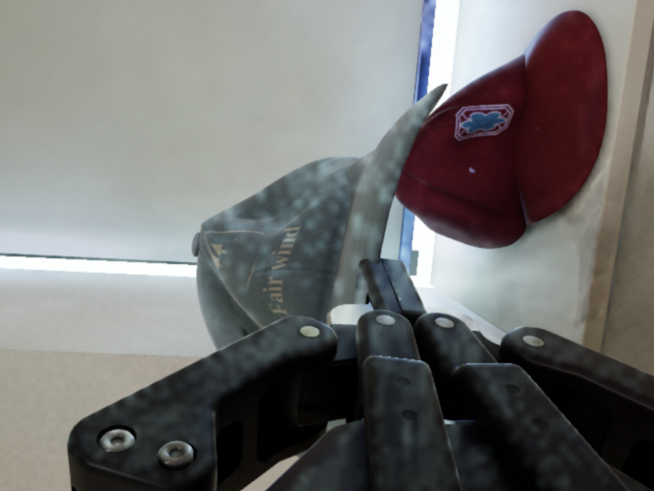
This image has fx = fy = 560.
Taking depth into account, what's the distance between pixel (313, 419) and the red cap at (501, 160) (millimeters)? 506 millimeters
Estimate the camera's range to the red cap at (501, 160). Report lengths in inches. 22.8 inches
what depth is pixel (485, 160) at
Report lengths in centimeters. 57.7 centimeters
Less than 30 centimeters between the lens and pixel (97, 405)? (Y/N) N
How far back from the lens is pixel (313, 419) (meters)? 0.119 meters
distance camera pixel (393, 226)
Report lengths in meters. 0.840 meters
